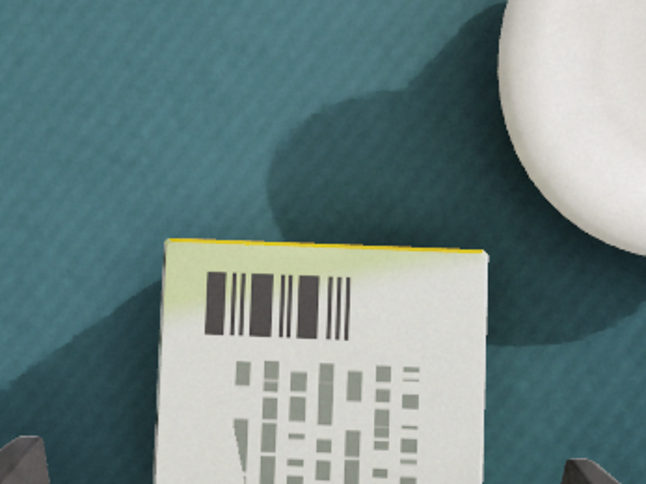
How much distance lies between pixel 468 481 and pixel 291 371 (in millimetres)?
27

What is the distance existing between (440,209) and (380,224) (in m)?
0.011

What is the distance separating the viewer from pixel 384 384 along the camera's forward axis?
4.31 inches

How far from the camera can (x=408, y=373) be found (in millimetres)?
109

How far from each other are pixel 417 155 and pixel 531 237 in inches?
1.01

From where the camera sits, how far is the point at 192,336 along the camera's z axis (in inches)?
4.30

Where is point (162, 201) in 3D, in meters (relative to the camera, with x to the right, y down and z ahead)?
(-0.030, -0.008, 0.153)

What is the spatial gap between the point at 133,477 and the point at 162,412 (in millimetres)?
51

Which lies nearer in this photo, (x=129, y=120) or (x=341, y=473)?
(x=341, y=473)

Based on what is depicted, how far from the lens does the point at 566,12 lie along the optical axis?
0.393ft

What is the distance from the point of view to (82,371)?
153 mm

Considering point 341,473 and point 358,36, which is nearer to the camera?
point 341,473

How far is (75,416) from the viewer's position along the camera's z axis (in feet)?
0.502

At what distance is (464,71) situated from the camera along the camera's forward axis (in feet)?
0.507

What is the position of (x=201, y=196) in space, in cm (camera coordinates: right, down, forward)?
(-2.3, -0.9, 15.3)

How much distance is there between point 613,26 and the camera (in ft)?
0.411

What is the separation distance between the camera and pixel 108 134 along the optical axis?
15.2 cm

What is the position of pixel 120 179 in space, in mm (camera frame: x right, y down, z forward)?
(-38, -12, 153)

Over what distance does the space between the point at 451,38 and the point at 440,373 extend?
7.2cm

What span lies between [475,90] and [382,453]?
75mm
